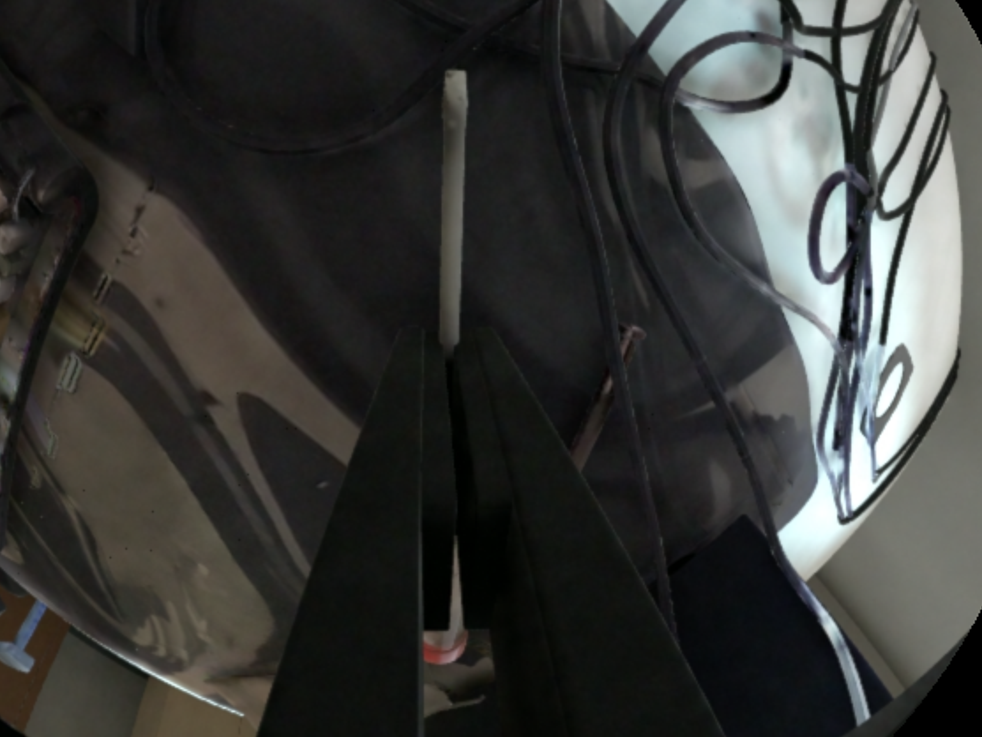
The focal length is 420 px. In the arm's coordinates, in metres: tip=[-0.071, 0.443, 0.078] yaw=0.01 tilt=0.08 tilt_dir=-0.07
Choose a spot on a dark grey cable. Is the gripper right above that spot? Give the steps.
Dark grey cable: at (650, 520)
Spot straight below the gripper: (432, 334)
Error right in the image ≈ 0.068 m
Error up in the image ≈ -0.059 m
Image right, in the arm's axes = (cos(yaw), sin(yaw)) = (cos(0.01), sin(0.01)) = (1.000, 0.010)
Image up, in the arm's axes = (-sin(yaw), cos(yaw)) = (-0.010, 1.000)
Move = error right × image right + error up × image up = 0.068 × (1.000, 0.010) + (-0.059) × (-0.010, 1.000) = (0.069, -0.058) m
New position = tip + move = (-0.071, 0.443) + (0.069, -0.058) = (-0.002, 0.385) m
Length of the move = √(0.069² + (-0.058)²) = 0.090 m
Lined up (within 0.02 m)? 0.090 ≥ 0.02, so no
